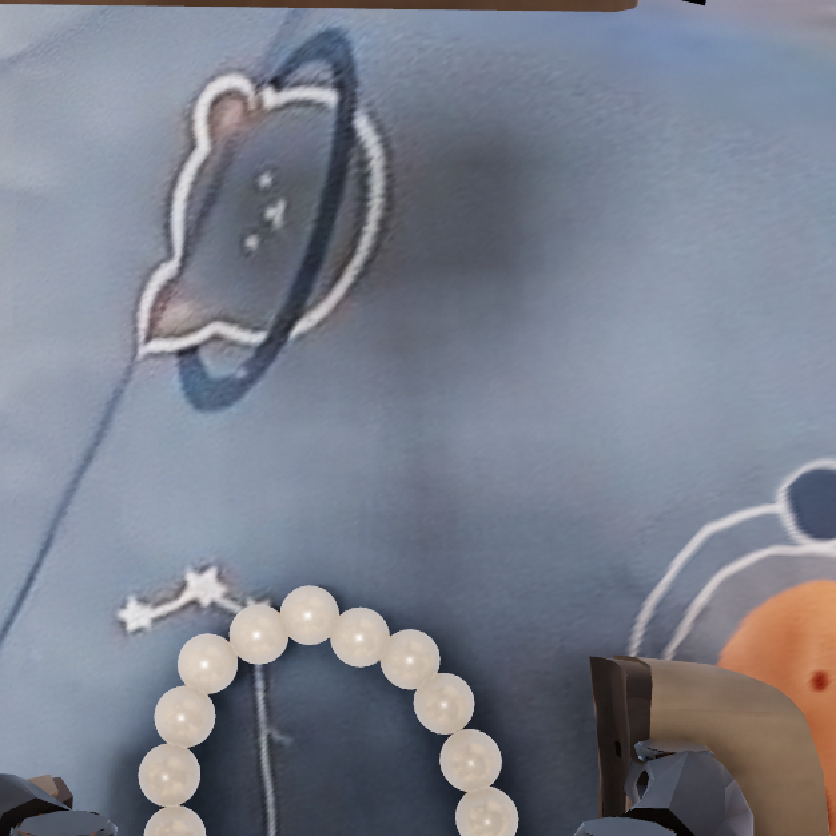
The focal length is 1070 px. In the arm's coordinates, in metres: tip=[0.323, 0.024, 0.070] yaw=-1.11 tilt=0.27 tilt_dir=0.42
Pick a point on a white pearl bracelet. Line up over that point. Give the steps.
White pearl bracelet: pixel (263, 641)
Spot straight below the gripper: (321, 828)
Gap right in the image: about -0.010 m
Gap up in the image: about 0.029 m
Image right, in the arm's axes = (cos(yaw), sin(yaw)) = (cos(-1.11), sin(-1.11)) = (0.445, -0.896)
Image up, in the arm's axes = (-sin(yaw), cos(yaw)) = (0.896, 0.445)
Move = gap right * image right + gap up * image up = -0.010 * (0.445, -0.896) + 0.029 * (0.896, 0.445) = (0.022, 0.022) m
Goal = tip + move = (0.323, 0.024) + (0.022, 0.022) = (0.345, 0.046) m
Length of the move = sqrt(0.022^2 + 0.022^2) = 0.031 m
Lined up to begin with (within 0.02 m)? 0.031 >= 0.02, so no
